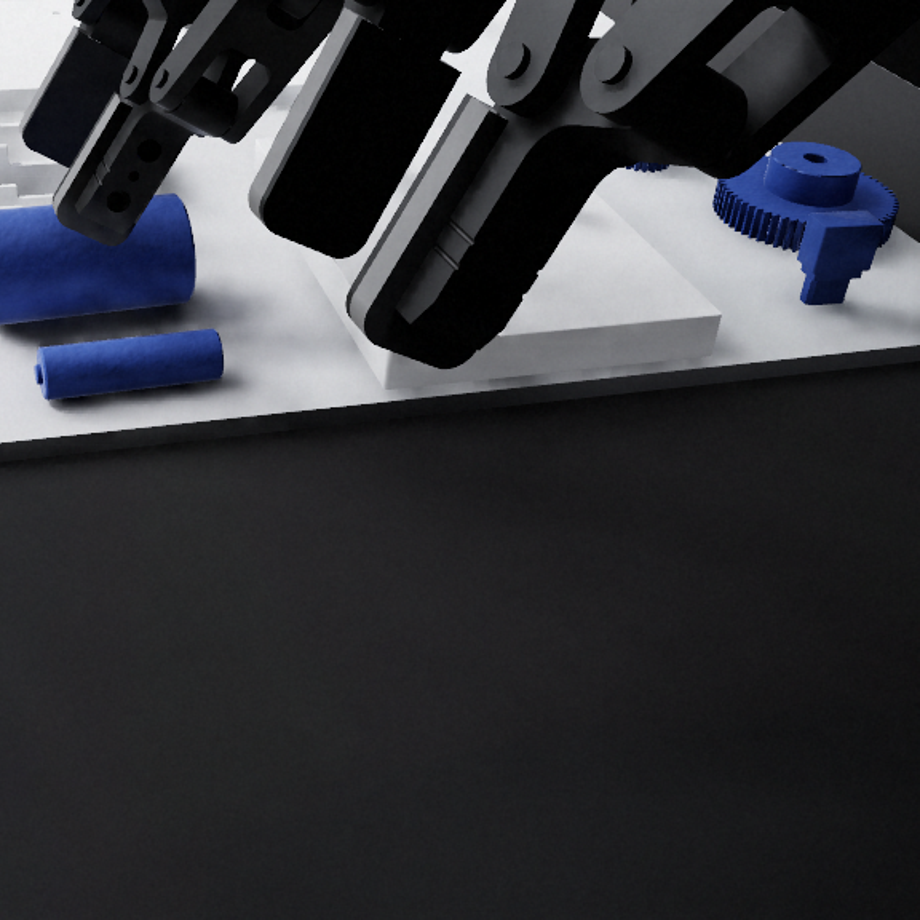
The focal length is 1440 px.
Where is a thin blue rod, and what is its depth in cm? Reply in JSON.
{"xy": [195, 360], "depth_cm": 39.3}
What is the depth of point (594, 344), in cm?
41.5
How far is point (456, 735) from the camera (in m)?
0.304
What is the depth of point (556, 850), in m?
0.280
